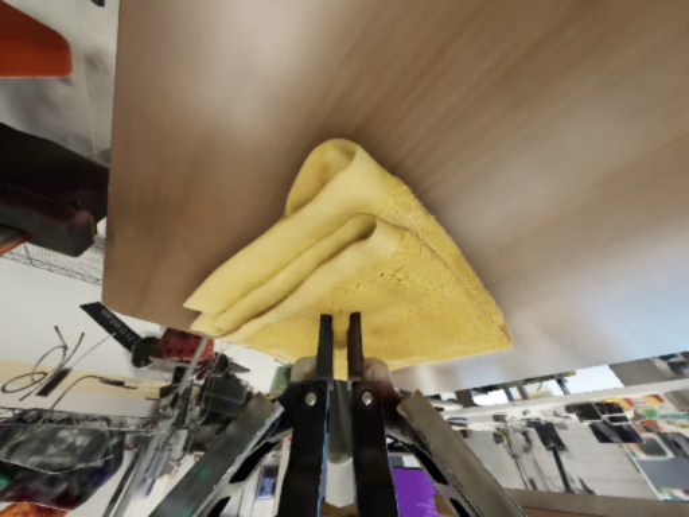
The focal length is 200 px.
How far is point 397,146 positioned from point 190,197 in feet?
0.285

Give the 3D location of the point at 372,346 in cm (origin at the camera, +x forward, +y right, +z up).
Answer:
(15.3, 2.1, -6.6)

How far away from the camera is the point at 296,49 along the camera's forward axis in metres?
0.055

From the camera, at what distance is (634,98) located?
0.204 feet

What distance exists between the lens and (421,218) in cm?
8.3

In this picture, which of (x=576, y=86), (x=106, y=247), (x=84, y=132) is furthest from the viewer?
(x=84, y=132)

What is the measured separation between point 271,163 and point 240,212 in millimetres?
29

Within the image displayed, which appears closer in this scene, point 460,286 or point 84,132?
point 460,286

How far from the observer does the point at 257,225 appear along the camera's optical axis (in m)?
0.097

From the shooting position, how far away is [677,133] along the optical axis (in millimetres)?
69

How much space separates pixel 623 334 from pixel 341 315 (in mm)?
263

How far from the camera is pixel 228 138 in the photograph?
0.232 ft

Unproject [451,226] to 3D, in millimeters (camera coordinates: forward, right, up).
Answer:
(97, 51, 15)

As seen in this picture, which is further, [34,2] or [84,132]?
[84,132]

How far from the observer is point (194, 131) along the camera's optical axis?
6.9cm

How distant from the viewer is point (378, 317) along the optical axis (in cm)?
11.9

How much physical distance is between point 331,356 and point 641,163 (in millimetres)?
143

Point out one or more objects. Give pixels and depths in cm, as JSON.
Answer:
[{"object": "yellow towel", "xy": [320, 233], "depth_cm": 8.5}]
